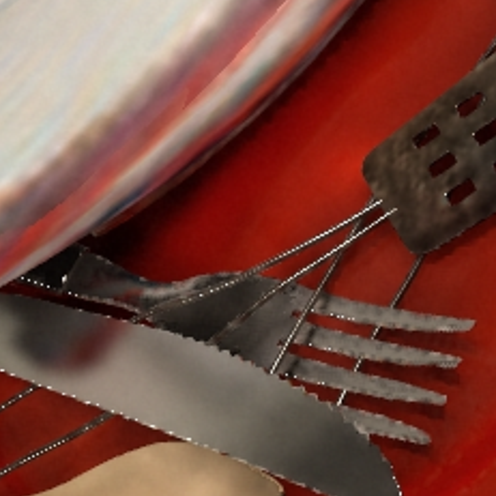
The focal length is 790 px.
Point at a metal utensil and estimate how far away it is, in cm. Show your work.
Location: (22, 338)
Edge pixels: (94, 407), (126, 320)
Apparent size = √((126 - 94)² + (407 - 320)²) = 93 px
Real size ≈ 1.7 cm
Depth = focal length × real size / apparent size = 790 × 1.7 / 93 = 14.4 cm
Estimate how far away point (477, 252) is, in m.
0.14
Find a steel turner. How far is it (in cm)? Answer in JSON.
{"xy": [417, 207], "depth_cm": 14.5}
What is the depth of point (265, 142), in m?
0.17
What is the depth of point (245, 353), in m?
0.15
